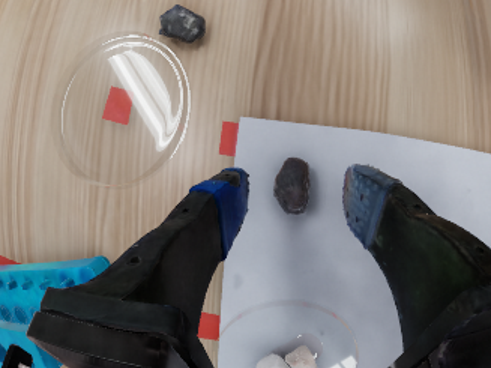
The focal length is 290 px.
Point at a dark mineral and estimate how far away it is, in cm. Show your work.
Position in the image: (289, 182)
Edge pixels: (292, 157), (292, 214)
Apparent size = 214 - 157 = 57 px
Actual size ≈ 2.9 cm
Distance = focal length * actual size / apparent size = 290 * 2.9 / 57 = 14.8 cm
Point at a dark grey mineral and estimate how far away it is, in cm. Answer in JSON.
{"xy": [174, 20], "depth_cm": 14.5}
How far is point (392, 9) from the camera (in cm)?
15.8
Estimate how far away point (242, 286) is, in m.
0.161
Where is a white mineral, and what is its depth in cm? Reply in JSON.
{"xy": [275, 365], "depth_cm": 14.7}
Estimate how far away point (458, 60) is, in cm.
15.9
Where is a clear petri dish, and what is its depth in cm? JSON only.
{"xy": [125, 86], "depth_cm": 15.8}
